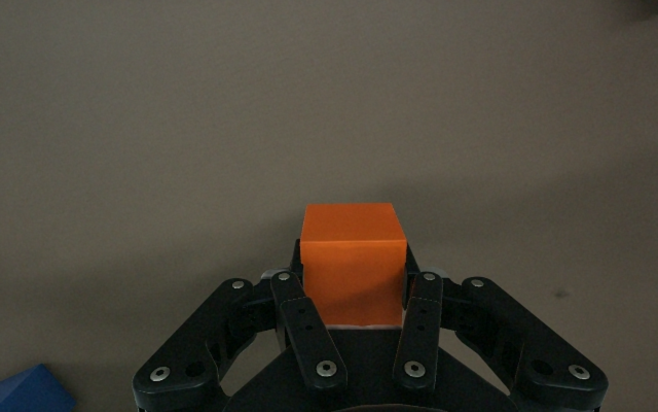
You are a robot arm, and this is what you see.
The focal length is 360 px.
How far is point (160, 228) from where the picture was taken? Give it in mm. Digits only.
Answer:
274
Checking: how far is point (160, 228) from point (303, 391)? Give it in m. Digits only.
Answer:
0.212
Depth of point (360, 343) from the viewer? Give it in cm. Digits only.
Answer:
12.1
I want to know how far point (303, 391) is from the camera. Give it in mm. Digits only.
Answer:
103
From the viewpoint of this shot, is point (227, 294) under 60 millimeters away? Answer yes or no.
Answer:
no
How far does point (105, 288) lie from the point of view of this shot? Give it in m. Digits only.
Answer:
0.290
